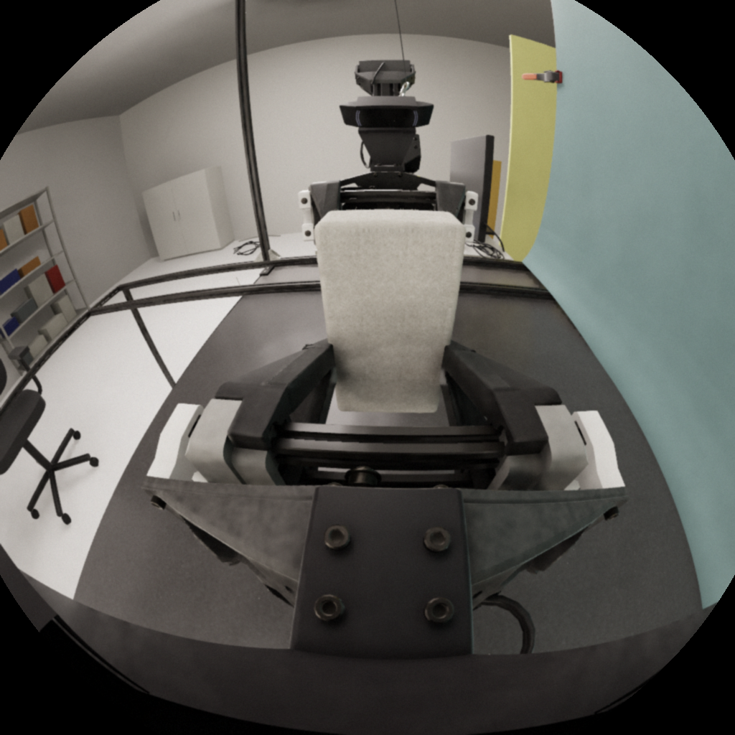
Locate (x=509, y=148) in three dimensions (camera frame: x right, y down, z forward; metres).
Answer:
(0.617, -0.950, 0.901)

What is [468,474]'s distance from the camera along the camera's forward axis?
0.102 meters

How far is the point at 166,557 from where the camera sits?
19.9cm

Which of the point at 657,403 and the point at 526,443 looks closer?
the point at 526,443

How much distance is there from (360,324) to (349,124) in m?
0.237

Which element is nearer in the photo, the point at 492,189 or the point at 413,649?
the point at 413,649

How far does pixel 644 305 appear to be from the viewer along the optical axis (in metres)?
0.292

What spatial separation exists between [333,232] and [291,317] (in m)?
0.442

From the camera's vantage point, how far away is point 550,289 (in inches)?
21.32

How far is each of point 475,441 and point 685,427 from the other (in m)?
0.398

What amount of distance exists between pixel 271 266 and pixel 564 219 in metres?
0.737

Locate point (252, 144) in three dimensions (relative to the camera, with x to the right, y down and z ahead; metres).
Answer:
(-0.273, -0.528, 0.509)

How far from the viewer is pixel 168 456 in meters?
0.075

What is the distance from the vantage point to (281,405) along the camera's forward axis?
83 millimetres

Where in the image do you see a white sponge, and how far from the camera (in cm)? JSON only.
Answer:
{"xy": [382, 306], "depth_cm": 12.0}

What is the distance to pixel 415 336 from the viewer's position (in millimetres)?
129

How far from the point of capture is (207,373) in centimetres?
40.9

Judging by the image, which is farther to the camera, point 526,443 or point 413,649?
point 526,443
